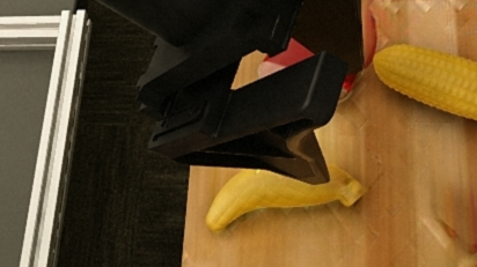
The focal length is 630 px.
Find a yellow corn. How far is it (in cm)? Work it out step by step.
Position in the image: (405, 75)
Edges: (440, 108), (457, 56)
Span in the image = √((457 - 440)² + (108 - 56)²) = 55 px
Physical span ≈ 3.4 cm
Depth = focal length · physical span / span in the image = 630 · 3.4 / 55 = 38.9 cm
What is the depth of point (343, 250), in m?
0.395
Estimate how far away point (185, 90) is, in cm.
26.3
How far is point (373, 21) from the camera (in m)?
0.450
